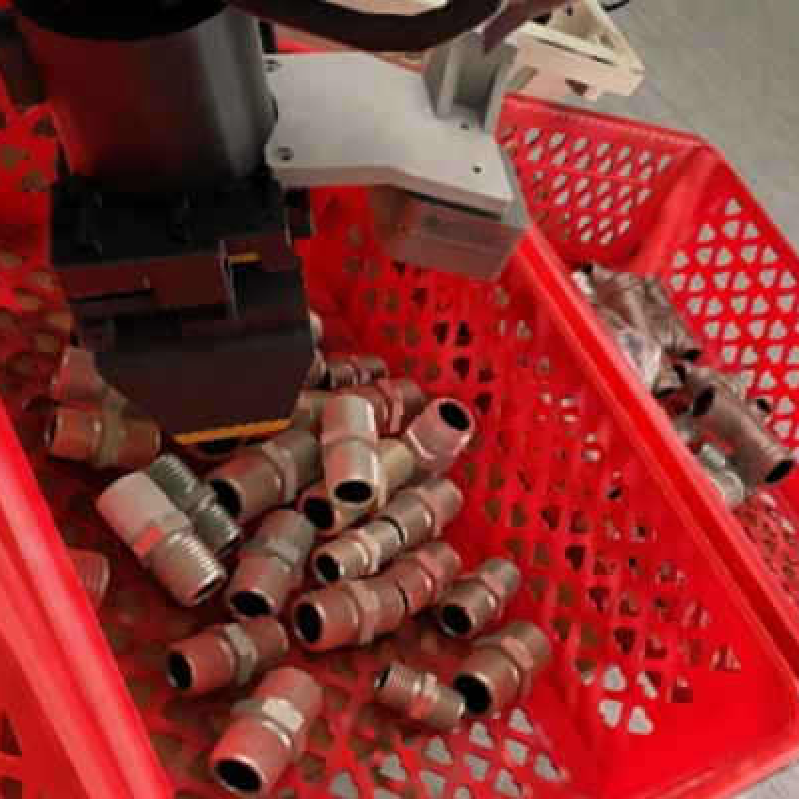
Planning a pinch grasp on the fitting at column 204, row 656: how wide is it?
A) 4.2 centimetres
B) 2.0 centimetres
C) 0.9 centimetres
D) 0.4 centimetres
B)
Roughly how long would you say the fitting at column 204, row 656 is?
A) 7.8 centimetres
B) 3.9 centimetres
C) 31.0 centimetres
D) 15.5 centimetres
B)
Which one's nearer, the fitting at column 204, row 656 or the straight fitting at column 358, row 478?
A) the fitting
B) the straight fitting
A)
